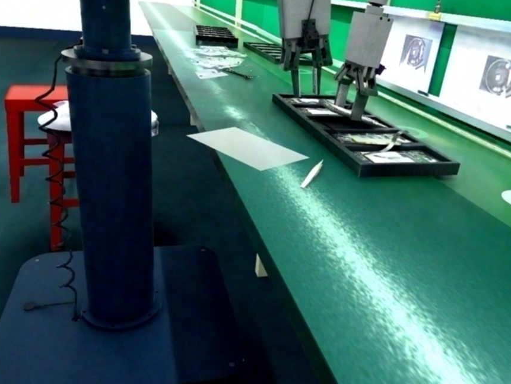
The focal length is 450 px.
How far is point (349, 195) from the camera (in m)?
0.66
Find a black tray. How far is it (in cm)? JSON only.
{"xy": [197, 29], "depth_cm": 228.3}
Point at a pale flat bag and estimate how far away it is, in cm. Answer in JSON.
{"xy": [231, 138], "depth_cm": 85.0}
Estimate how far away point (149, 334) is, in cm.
101.2
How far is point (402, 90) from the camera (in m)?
1.27
